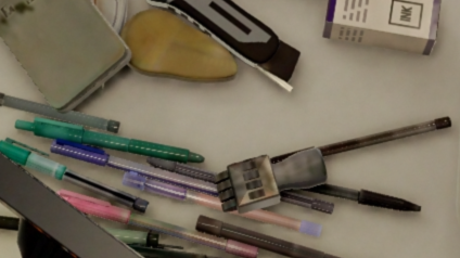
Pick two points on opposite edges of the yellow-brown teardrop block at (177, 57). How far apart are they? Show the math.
Physical span ≈ 4.4 cm
Edges: (175, 78), (183, 21)
Span in the image = √((183 - 175)² + (78 - 21)²) = 58 px
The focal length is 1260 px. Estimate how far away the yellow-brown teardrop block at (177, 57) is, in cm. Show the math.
Depth = focal length · physical span / span in the image = 1260 · 4.4 / 58 = 95.6 cm
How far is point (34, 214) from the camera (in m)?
0.492
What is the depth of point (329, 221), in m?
0.902
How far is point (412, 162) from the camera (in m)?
0.921
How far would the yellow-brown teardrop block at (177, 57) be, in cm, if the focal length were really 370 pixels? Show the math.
Depth = focal length · physical span / span in the image = 370 · 4.4 / 58 = 28.1 cm
